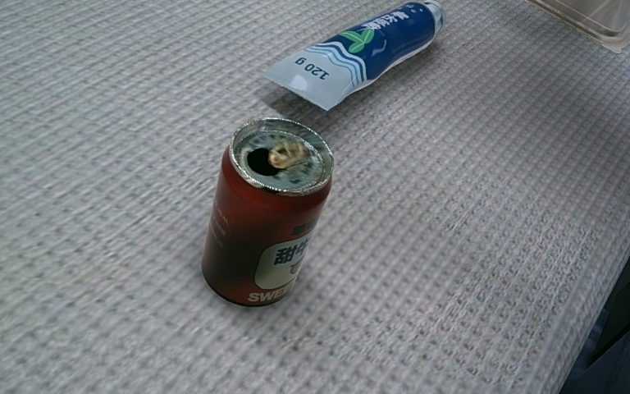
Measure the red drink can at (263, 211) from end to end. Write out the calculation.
Physical span ≈ 9.9 cm
Edge pixels: (233, 303), (293, 121)
Span in pixels = √((293 - 233)² + (303 - 121)²) = 192 px
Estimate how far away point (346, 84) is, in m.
0.449
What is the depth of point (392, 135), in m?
0.475
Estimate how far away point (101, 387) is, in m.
0.302
